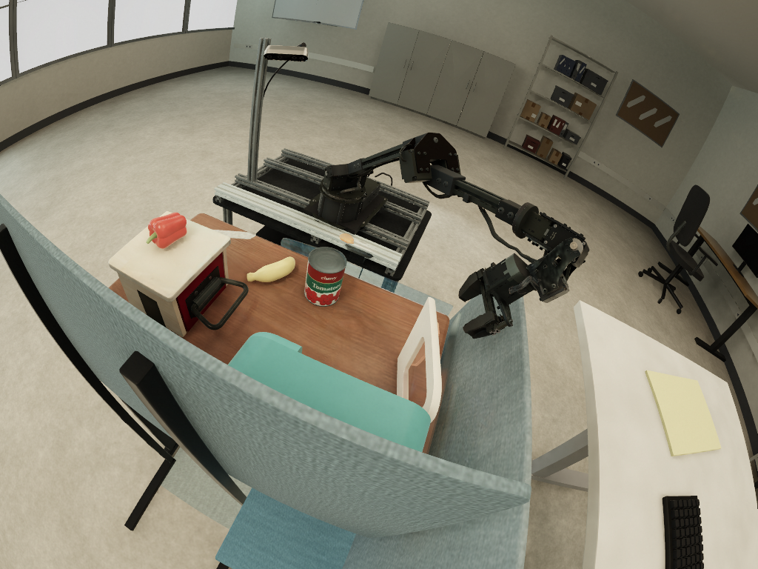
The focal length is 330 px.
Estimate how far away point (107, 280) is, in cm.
118.3
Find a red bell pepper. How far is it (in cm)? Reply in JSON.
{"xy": [168, 233], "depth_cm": 40.9}
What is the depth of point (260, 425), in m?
0.172
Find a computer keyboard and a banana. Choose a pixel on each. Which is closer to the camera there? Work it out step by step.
Computer keyboard: at (679, 508), depth: about 31.2 cm
Banana: at (282, 267), depth: about 56.4 cm
Compare the depths: 31.2 < 56.4
Closer: computer keyboard
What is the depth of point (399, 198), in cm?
96.7
